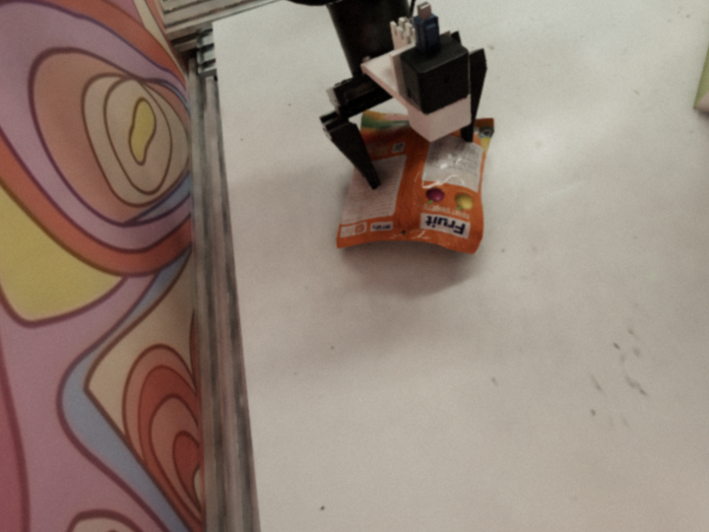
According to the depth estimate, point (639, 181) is 32 centimetres from the camera.
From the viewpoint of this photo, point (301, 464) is 29 centimetres away.
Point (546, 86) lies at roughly 37 centimetres from the camera.
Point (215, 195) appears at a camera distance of 43 centimetres.
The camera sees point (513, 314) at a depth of 30 centimetres.
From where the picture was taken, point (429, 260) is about 33 centimetres away.
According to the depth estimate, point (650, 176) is 32 centimetres from the camera.
